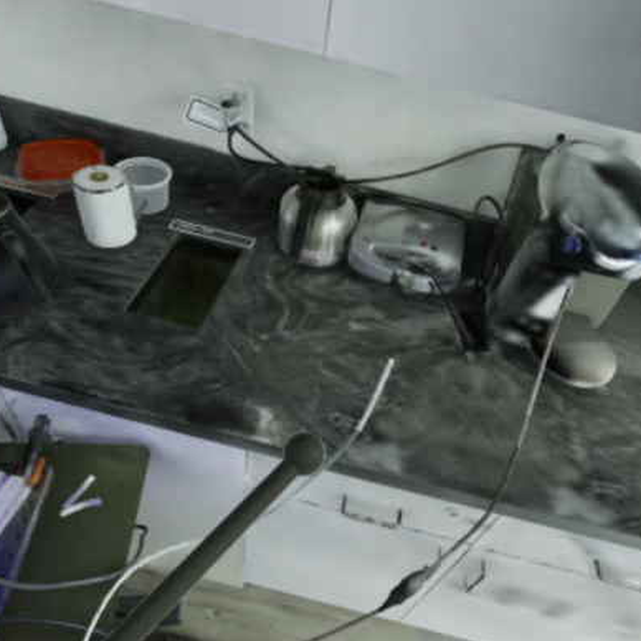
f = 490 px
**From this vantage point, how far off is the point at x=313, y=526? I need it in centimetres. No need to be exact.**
96 centimetres.

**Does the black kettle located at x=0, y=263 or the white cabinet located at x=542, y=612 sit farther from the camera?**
The white cabinet.

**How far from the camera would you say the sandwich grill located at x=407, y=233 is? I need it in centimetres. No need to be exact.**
100 centimetres.

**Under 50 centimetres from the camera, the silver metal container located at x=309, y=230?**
No.

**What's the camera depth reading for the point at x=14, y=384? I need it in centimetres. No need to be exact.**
79 centimetres.

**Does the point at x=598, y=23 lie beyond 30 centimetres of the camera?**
Yes.

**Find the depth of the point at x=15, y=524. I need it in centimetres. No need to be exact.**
74 centimetres.

